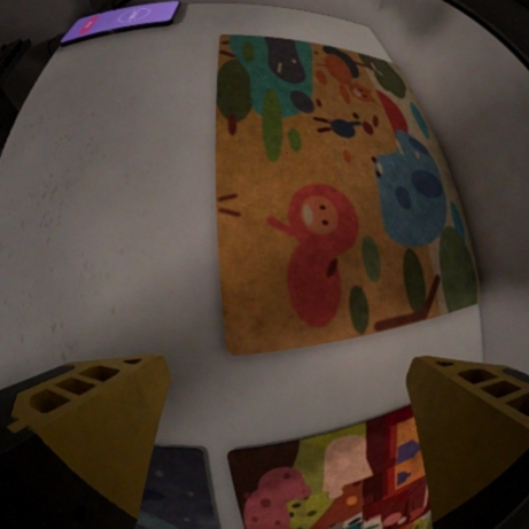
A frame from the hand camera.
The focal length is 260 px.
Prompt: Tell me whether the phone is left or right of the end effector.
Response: Left.

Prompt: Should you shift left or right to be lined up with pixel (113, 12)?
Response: Left.

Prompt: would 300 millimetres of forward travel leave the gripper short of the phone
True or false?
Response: False.

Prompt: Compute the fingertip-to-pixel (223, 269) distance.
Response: 84 millimetres.

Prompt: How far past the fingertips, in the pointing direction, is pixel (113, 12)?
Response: 215 millimetres.

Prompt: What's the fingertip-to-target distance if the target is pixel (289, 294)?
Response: 73 millimetres.

